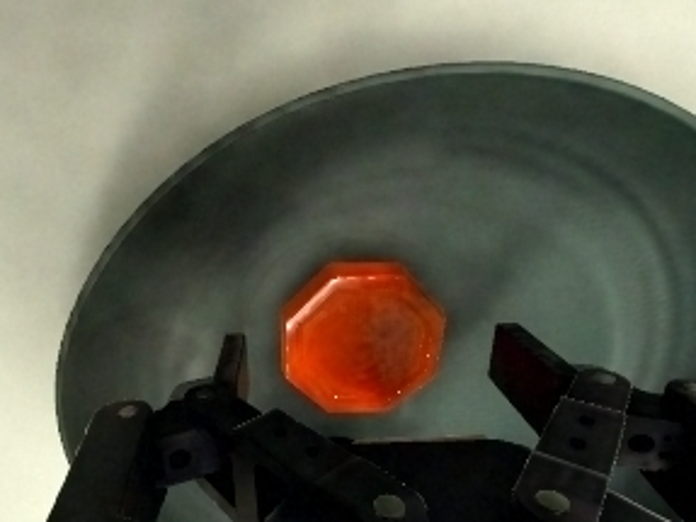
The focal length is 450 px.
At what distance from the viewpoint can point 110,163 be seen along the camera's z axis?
144mm

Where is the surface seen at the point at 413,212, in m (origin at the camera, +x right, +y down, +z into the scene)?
(0.019, -0.014, 0.164)

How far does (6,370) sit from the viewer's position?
0.163m

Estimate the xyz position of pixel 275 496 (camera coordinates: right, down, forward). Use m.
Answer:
(-0.017, 0.053, 0.092)

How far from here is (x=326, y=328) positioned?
0.531 feet

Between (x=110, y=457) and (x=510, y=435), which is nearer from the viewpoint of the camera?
(x=110, y=457)

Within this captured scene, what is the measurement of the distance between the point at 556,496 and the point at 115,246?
11.3 centimetres

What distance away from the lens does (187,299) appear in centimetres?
15.9

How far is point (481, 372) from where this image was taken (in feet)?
0.635

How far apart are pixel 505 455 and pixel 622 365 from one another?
133 millimetres

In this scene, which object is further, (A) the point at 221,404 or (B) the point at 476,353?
(B) the point at 476,353

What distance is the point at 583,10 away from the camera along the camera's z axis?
15.4 cm

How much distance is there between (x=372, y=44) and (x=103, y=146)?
88 millimetres

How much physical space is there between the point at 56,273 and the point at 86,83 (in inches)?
2.61

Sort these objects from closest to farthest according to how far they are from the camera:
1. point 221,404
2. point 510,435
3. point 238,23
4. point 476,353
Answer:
point 221,404, point 238,23, point 476,353, point 510,435

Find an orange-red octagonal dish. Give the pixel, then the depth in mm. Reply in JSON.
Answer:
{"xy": [372, 309], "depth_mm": 162}

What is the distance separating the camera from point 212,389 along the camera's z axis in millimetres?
108

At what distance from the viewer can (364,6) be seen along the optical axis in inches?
5.62
